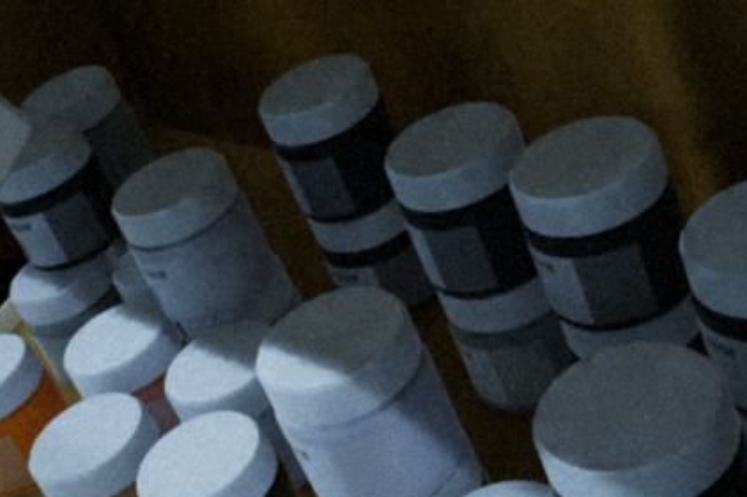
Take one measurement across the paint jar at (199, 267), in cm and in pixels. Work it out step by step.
Real size ≈ 4.7 cm
Edge pixels: (153, 291), (263, 234)
Size in pixels = √((263 - 153)² + (291 - 234)²) = 124 px
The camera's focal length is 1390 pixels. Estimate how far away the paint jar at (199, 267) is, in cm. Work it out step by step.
Distance = focal length · real size / size in pixels = 1390 · 4.7 / 124 = 52.7 cm
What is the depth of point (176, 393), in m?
0.496
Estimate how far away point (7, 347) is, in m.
0.571
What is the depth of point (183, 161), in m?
0.525
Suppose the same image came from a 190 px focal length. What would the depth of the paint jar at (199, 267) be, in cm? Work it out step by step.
Distance = focal length · real size / size in pixels = 190 · 4.7 / 124 = 7.2 cm
